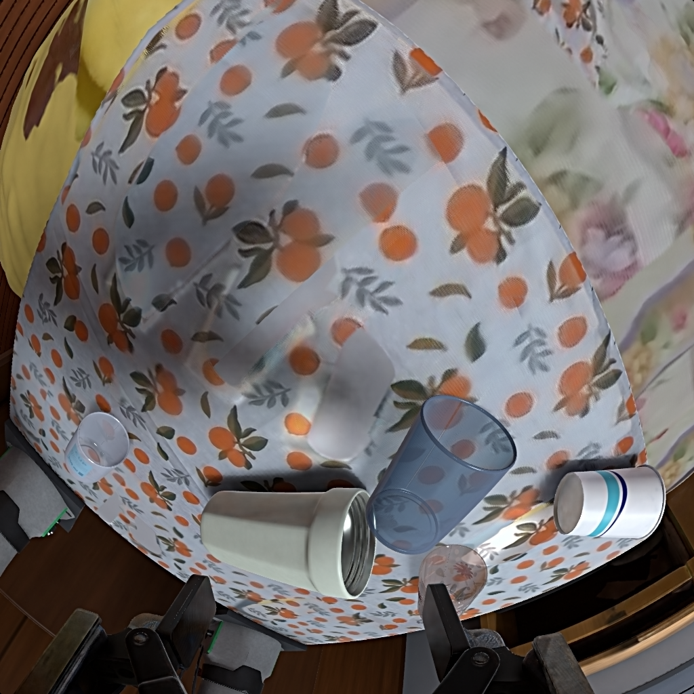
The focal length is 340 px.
1. Operator question: how far should I jog the arm left/right and up/down to center on the blue plastic cup at (425, 510) (centimeters)? No need to be exact.
Right by 6 cm, then up by 0 cm
2. How much approach distance remains between the fingertips and the cream tumbler (centimeters)? No need to be exact.
9 cm
3. Tell me whether the translucent plastic cup at (90, 437) sits left of the fingers.
Yes
4. Test item: indicate whether the white paper cup at (631, 514) is located left or right of the gripper.
Right
5. What's the offset between my fingertips and the point at (518, 319), per axis of my own frame (centimeters)? No need to be exact.
Right by 12 cm, then up by 12 cm, then forward by 7 cm
6. need to line up on the point at (261, 34), how much each way
(Unit: centimeters) No need to be exact.
Left by 4 cm, then up by 29 cm
7. what move, relative to the hand itself, reaches the point at (78, 373)
(Unit: centimeters) No need to be exact.
Left by 26 cm, then up by 7 cm, then forward by 15 cm
